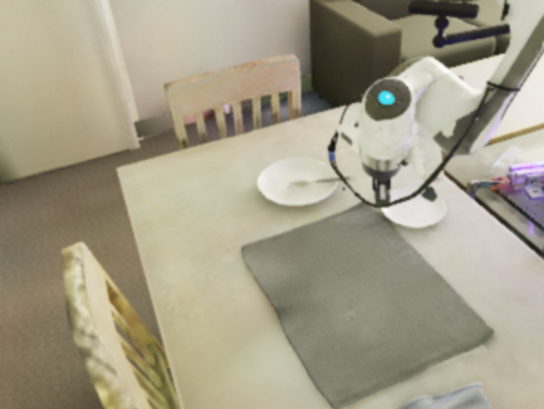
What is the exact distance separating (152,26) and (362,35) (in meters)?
1.074

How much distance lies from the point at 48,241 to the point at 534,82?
2240mm

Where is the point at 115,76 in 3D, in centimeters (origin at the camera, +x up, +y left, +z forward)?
(66.4, 81.6, 272.0)

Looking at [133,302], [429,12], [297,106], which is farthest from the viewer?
[133,302]

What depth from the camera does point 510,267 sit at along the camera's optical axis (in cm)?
108.2

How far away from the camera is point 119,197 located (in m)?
2.641

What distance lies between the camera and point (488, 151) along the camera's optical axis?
144.1 cm

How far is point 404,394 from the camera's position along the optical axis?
88.2 centimetres

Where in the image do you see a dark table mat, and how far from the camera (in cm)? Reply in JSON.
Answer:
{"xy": [331, 282], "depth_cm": 107.8}

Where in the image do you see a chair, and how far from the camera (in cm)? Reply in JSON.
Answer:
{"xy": [134, 403], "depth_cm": 75.7}

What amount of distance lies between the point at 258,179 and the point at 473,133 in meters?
0.605

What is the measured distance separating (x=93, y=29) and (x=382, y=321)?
7.110ft

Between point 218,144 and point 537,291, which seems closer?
point 537,291

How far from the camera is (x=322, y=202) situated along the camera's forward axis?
1.285 metres

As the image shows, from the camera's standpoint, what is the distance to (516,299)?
1021mm

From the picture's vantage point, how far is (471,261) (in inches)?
43.37

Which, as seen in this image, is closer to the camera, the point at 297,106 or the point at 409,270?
the point at 409,270

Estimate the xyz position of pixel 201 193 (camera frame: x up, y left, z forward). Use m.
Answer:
(0.029, 0.179, 1.349)

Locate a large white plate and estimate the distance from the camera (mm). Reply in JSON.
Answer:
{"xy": [286, 172], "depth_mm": 1374}

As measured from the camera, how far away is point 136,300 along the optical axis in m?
2.093
